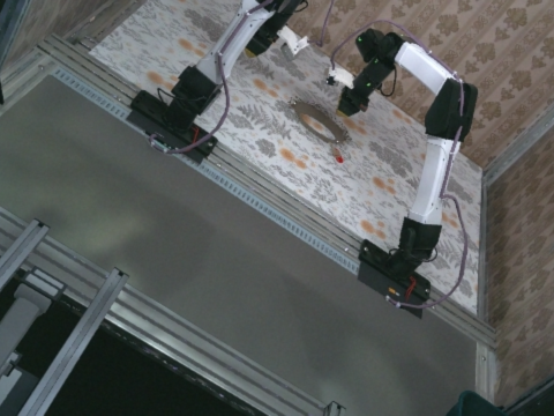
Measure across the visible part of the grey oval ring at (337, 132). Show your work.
Actual span ≈ 18.5 cm
Edge pixels: (290, 98), (345, 141)
Span in pixels = √((345 - 290)² + (141 - 98)²) = 70 px
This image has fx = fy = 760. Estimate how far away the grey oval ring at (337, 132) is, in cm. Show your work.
Depth = focal length × actual span / span in pixels = 760 × 18.5 / 70 = 200.9 cm
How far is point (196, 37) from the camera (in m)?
1.95
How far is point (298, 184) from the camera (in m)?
1.79
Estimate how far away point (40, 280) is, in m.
0.87
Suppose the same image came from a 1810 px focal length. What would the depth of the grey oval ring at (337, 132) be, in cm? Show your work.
Depth = focal length × actual span / span in pixels = 1810 × 18.5 / 70 = 478.4 cm
